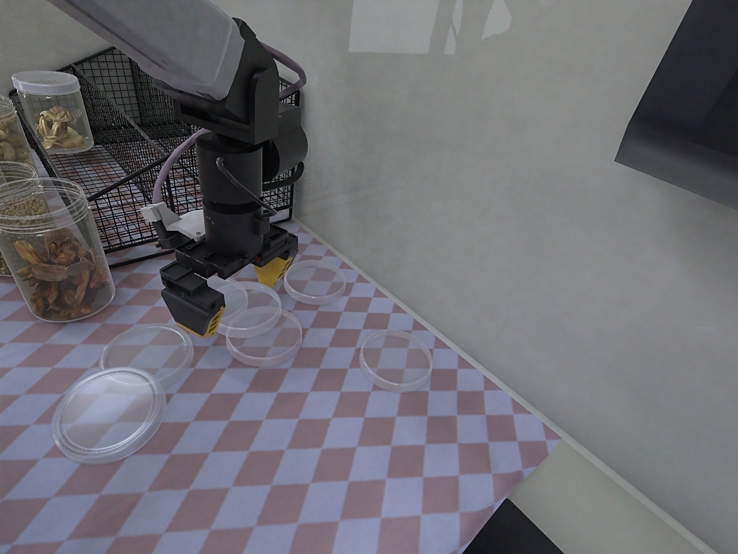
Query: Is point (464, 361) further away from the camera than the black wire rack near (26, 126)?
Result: No.
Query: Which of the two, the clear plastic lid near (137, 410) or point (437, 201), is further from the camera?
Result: Point (437, 201).
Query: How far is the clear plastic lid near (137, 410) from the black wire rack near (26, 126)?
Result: 0.523m.
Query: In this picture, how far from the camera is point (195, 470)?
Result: 0.335m.
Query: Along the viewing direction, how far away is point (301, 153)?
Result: 0.430m.
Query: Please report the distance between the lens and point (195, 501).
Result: 0.316m.
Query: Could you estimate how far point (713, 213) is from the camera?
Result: 0.272m.
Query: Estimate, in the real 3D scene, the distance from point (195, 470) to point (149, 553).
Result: 0.062m.
